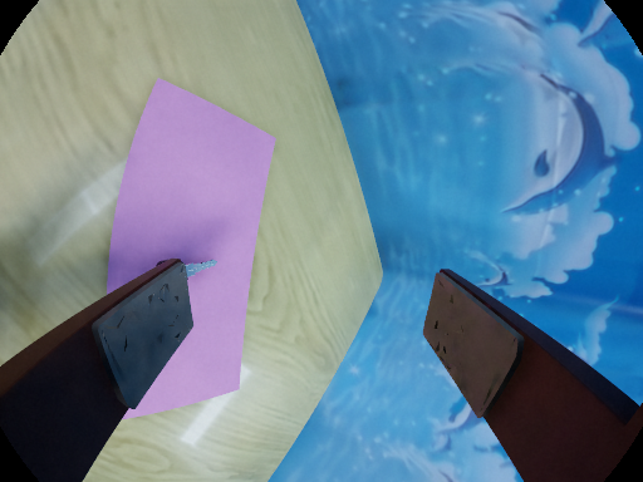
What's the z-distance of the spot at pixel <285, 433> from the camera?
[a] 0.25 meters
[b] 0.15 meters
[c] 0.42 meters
a
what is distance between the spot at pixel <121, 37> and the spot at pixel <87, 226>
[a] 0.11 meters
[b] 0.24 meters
a
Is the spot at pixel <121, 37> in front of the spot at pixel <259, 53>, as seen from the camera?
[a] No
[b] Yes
b
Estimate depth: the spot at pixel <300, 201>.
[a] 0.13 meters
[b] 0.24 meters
b
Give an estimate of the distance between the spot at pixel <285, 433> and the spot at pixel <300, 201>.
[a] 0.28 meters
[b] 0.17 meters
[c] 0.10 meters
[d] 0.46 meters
a
